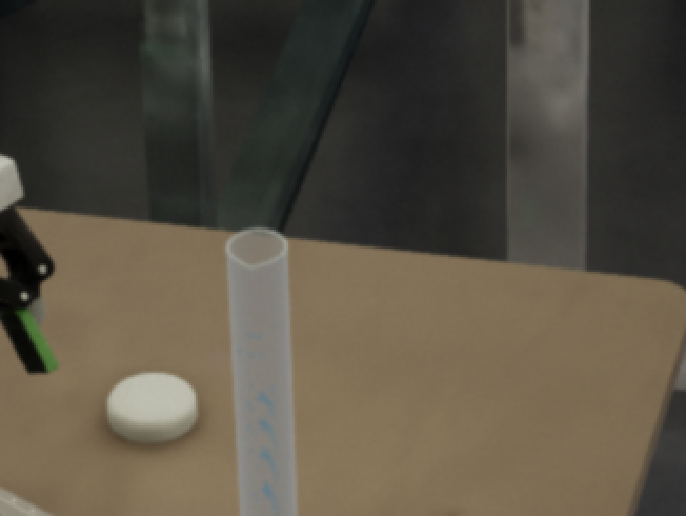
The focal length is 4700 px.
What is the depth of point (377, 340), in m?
2.85
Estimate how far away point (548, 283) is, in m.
2.89
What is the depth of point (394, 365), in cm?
282.8
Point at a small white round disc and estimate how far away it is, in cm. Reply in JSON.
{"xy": [160, 403], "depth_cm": 278.8}
